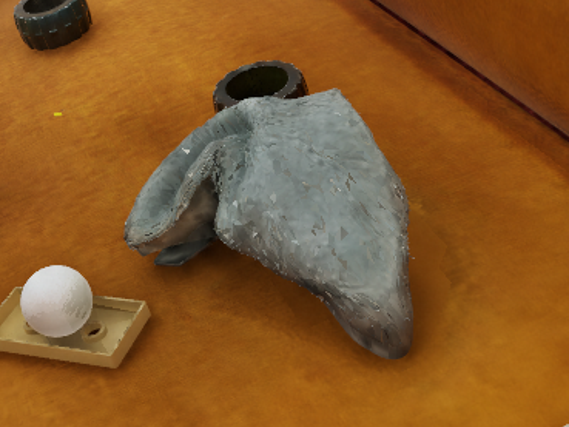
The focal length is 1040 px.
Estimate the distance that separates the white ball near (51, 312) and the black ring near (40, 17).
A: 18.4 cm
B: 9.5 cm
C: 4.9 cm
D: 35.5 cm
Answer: D: 35.5 cm
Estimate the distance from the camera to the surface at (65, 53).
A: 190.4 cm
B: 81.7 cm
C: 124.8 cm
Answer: B: 81.7 cm
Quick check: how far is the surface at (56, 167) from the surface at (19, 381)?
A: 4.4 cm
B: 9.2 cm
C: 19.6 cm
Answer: C: 19.6 cm
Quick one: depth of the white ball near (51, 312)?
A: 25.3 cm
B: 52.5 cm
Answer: B: 52.5 cm
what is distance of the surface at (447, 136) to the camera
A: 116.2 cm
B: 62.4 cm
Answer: B: 62.4 cm
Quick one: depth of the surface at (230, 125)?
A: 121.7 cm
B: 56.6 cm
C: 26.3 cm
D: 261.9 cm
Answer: B: 56.6 cm
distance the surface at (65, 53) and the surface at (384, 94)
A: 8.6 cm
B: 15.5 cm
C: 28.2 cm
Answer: C: 28.2 cm
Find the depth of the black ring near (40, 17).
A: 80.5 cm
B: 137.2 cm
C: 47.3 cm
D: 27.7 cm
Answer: A: 80.5 cm
